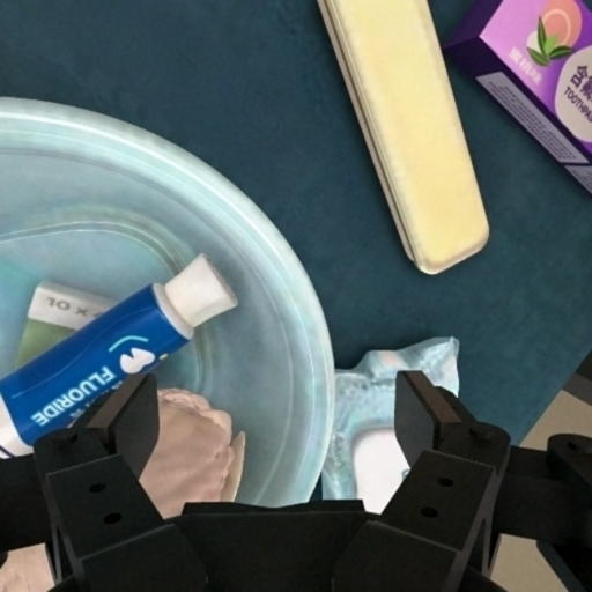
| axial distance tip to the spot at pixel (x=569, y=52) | 6 inches |
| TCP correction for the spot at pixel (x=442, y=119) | right: 4 inches, up: 4 inches |
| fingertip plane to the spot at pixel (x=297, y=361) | 3 inches |
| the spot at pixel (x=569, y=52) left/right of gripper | right |
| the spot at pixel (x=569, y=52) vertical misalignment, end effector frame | up: 5 inches |
